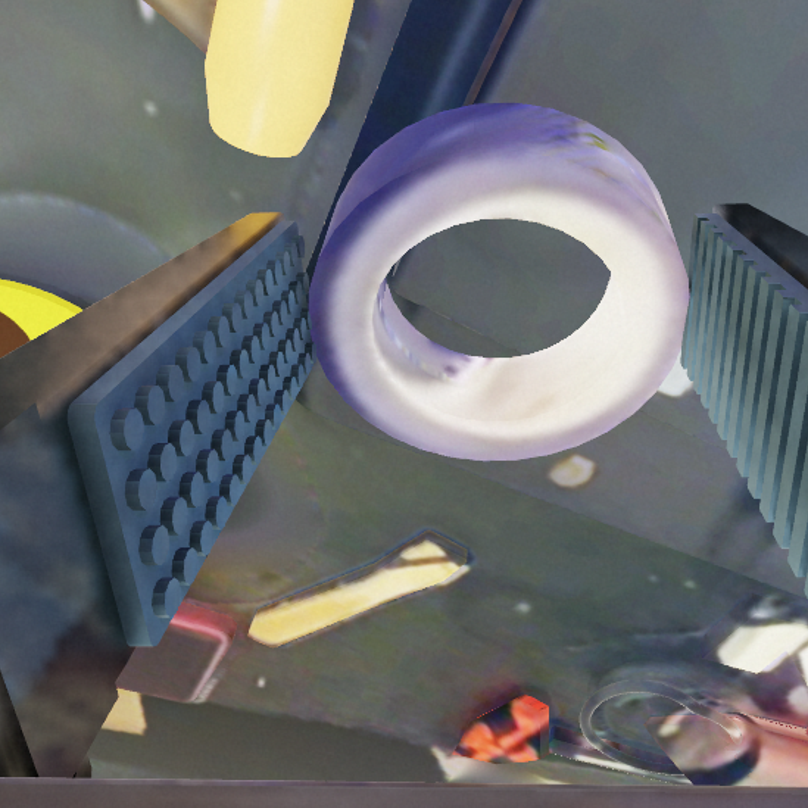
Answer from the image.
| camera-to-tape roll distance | 4.8 inches |
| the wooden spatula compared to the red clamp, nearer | the wooden spatula |
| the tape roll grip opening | 2.0 inches |
